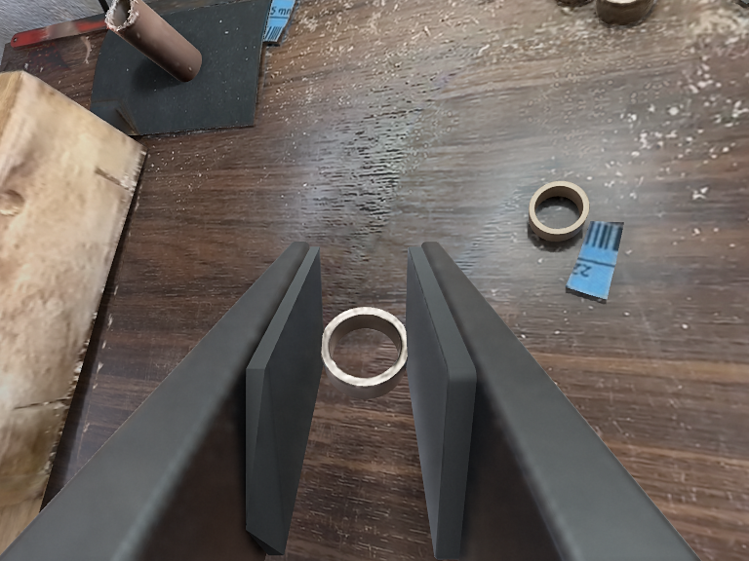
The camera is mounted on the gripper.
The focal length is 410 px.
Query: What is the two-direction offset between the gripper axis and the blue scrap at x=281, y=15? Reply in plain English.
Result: 4.8 centimetres left and 9.9 centimetres up.
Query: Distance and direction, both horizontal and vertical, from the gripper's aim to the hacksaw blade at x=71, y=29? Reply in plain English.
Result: 20.9 centimetres left and 10.6 centimetres up, then it's aligned.
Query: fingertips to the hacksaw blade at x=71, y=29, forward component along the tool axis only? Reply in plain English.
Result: The hacksaw blade at x=71, y=29 is 24.5 centimetres ahead.
